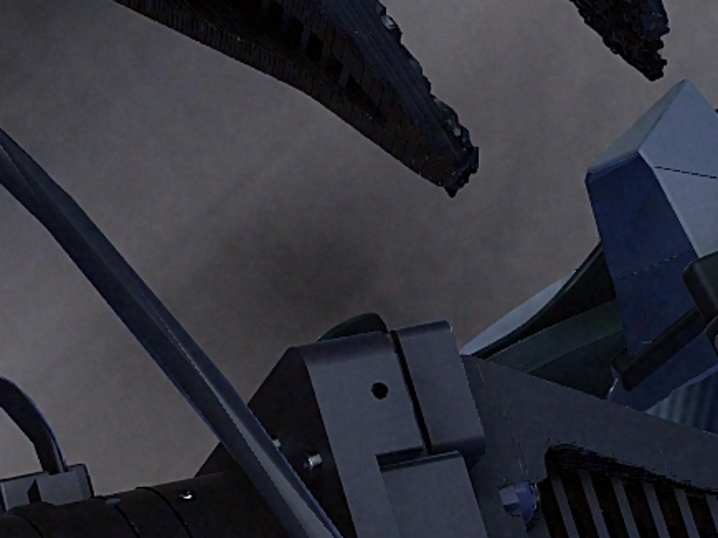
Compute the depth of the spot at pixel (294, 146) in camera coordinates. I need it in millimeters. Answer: 870 mm.
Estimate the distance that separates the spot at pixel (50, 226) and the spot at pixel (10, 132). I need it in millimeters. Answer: 363 mm.
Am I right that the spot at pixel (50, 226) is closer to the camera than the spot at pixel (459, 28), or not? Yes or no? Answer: Yes.
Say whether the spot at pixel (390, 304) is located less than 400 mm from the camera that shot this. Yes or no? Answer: No.
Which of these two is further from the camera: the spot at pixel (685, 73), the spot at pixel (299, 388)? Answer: The spot at pixel (685, 73).
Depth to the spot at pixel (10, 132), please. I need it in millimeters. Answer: 874 mm.
